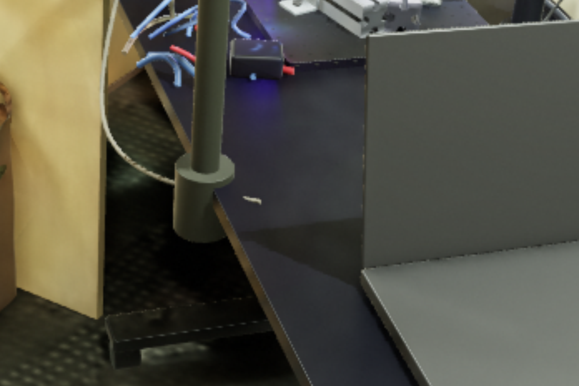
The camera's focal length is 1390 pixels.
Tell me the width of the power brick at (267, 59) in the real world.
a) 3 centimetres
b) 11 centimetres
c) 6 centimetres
c) 6 centimetres
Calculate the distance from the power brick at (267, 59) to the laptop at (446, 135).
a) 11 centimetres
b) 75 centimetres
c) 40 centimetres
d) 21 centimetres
c) 40 centimetres
